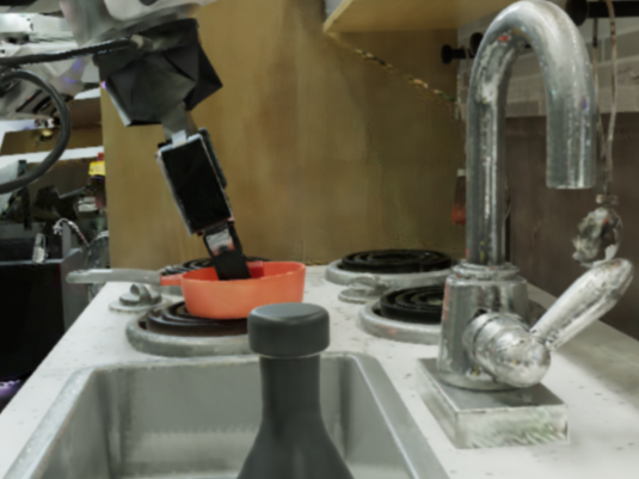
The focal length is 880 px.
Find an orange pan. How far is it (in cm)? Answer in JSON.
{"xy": [209, 304], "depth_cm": 57.7}
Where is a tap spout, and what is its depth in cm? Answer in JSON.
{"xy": [484, 161], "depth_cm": 41.5}
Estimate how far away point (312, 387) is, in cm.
17.4
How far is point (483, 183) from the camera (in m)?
0.417
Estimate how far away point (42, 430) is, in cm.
43.0
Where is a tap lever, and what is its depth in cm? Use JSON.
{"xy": [518, 364], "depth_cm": 37.6}
